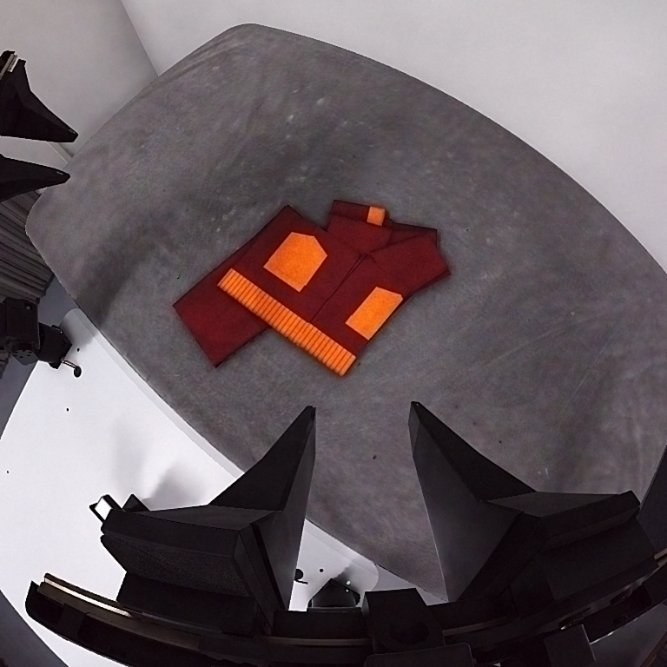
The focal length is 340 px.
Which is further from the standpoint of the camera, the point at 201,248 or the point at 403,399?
the point at 201,248

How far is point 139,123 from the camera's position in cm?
55.5

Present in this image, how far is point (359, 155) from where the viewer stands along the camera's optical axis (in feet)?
1.72

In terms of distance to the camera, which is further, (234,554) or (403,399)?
(403,399)

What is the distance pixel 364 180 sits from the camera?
0.51m

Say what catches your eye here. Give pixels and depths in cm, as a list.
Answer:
- dark red garment (320,279): 46.8 cm

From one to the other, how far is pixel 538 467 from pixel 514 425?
0.08 m

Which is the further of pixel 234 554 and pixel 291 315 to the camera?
pixel 291 315

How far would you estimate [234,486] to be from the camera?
7.6 centimetres

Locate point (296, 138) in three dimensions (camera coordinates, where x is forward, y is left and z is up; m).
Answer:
(0.532, 0.065, 0.344)

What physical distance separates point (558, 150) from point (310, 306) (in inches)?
23.03

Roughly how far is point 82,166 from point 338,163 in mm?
563

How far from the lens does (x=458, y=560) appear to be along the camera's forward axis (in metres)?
0.07

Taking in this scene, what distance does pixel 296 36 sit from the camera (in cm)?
60.4

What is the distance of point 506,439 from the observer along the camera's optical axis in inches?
17.12

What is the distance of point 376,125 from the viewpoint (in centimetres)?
53.7

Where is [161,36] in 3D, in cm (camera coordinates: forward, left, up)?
(81.9, 65.0, 111.8)

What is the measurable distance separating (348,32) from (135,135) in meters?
0.51
